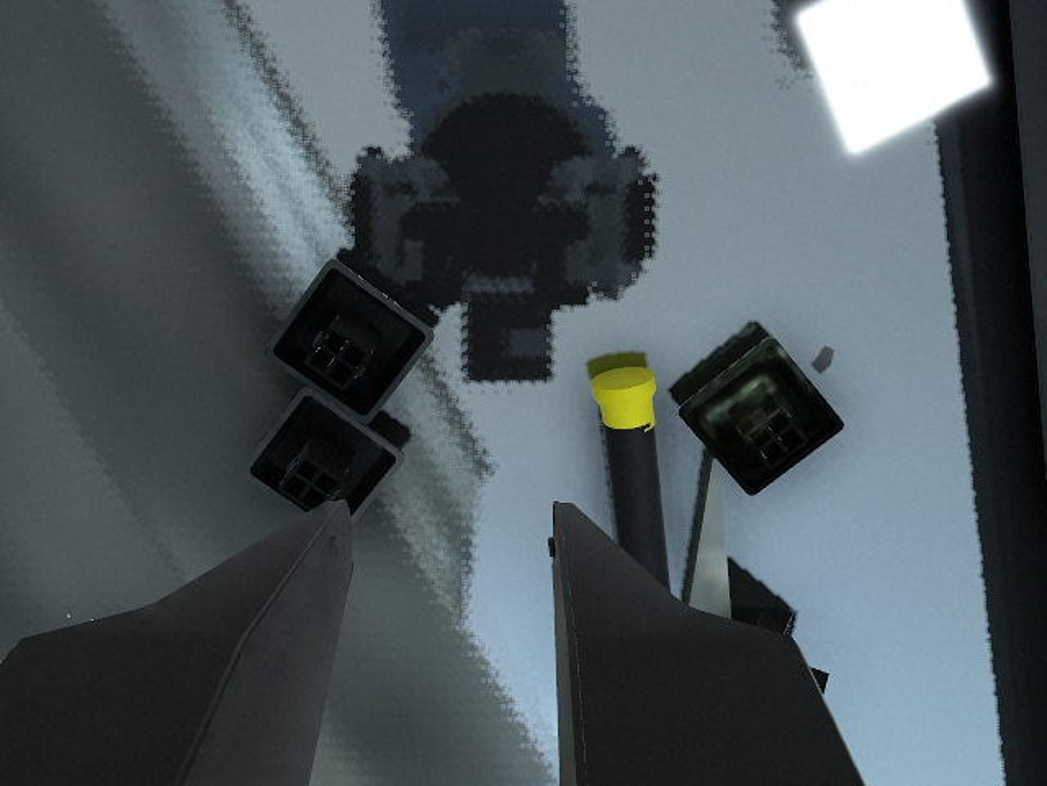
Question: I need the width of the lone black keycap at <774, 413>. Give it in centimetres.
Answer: 1.7 centimetres

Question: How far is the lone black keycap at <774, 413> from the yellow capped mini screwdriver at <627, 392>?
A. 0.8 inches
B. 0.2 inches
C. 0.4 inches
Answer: A

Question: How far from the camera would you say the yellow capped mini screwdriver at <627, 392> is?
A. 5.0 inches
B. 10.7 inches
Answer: A

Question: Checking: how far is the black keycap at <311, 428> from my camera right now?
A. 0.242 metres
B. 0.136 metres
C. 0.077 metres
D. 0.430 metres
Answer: B

